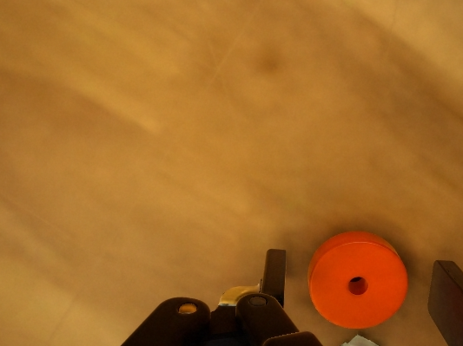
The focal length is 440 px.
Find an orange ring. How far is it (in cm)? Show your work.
Location: (375, 259)
Edge pixels: (308, 280), (408, 280)
Size in the image = 408 - 308 = 100 px
Physical size ≈ 3.7 cm
Depth = focal length * physical size / size in the image = 440 * 3.7 / 100 = 16.3 cm
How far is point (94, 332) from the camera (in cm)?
18.1
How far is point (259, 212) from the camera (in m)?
0.167
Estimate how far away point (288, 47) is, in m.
0.151
